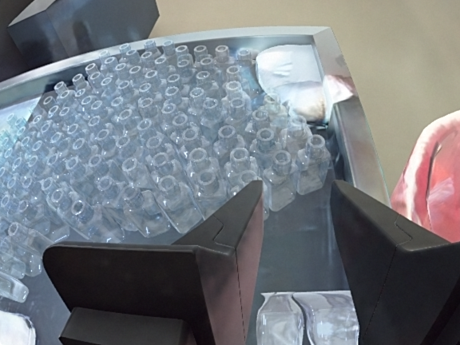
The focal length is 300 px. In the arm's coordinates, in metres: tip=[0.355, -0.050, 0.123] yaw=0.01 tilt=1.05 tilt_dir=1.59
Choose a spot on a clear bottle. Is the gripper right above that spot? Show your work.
Clear bottle: at (99, 229)
Spot straight below the gripper: (282, 293)
Gap right in the image ≈ -0.192 m
Gap up in the image ≈ 0.055 m
Image right, in the arm's axes = (cos(yaw), sin(yaw)) = (cos(0.01), sin(0.01)) = (1.000, 0.010)
Image up, in the arm's axes = (-sin(yaw), cos(yaw)) = (-0.010, 1.000)
Move = gap right × image right + gap up × image up = -0.192 × (1.000, 0.010) + 0.055 × (-0.010, 1.000) = (-0.193, 0.053) m
Goal = tip + move = (0.355, -0.050) + (-0.193, 0.053) = (0.162, 0.003) m
Distance to move = √((-0.193)² + 0.053²) = 0.200 m
Lined up (within 0.02 m)? 0.200 ≥ 0.02, so no
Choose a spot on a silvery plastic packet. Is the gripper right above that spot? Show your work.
Silvery plastic packet: at (275, 319)
Spot straight below the gripper: (282, 293)
Gap right in the image ≈ -0.006 m
Gap up in the image ≈ -0.025 m
Image right, in the arm's axes = (cos(yaw), sin(yaw)) = (cos(0.01), sin(0.01)) = (1.000, 0.010)
Image up, in the arm's axes = (-sin(yaw), cos(yaw)) = (-0.010, 1.000)
Move = gap right × image right + gap up × image up = -0.006 × (1.000, 0.010) + (-0.025) × (-0.010, 1.000) = (-0.006, -0.025) m
Goal = tip + move = (0.355, -0.050) + (-0.006, -0.025) = (0.349, -0.075) m
Distance to move = √((-0.006)² + (-0.025)²) = 0.026 m
Lined up (within 0.02 m)? 0.026 ≥ 0.02, so no
